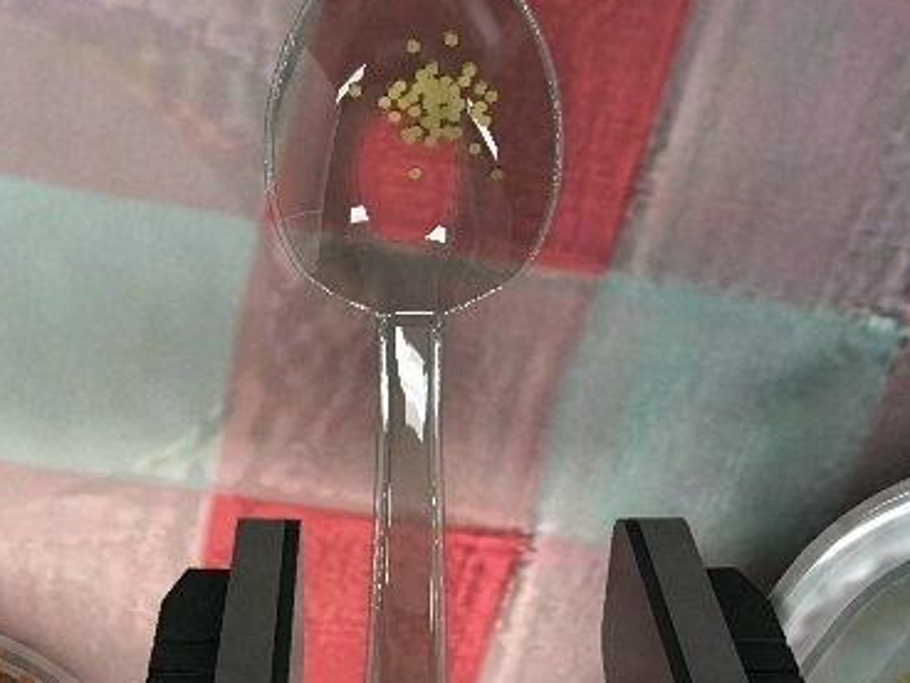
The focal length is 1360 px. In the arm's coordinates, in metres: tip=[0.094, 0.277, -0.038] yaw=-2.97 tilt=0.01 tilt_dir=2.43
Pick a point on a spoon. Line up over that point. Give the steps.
Spoon: at (466, 8)
Going straight down, the gripper lands at: (441, 466)
Gap right in the image ≈ 0.002 m
Gap up in the image ≈ 0.058 m
Image right, in the arm's axes = (cos(yaw), sin(yaw)) = (cos(-2.97), sin(-2.97)) = (-0.985, -0.171)
Image up, in the arm's axes = (-sin(yaw), cos(yaw)) = (0.171, -0.985)
Move = gap right × image right + gap up × image up = 0.002 × (-0.985, -0.171) + 0.058 × (0.171, -0.985) = (0.008, -0.057) m
New position = tip + move = (0.094, 0.277) + (0.008, -0.057) = (0.102, 0.220) m
Length of the move = √(0.008² + (-0.057)²) = 0.058 m
Already lined up (within 0.02 m)? 0.058 ≥ 0.02, so no
